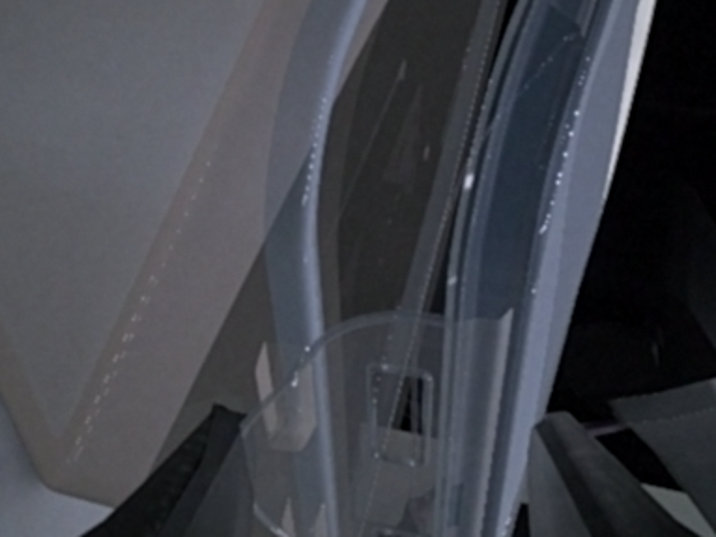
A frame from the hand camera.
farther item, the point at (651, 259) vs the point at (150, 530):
the point at (651, 259)
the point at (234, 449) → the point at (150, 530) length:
26 mm
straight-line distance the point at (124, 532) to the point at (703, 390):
369 mm
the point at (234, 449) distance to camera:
130 mm
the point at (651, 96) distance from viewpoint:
1671 mm
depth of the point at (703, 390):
438 mm
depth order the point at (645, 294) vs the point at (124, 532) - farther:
the point at (645, 294)
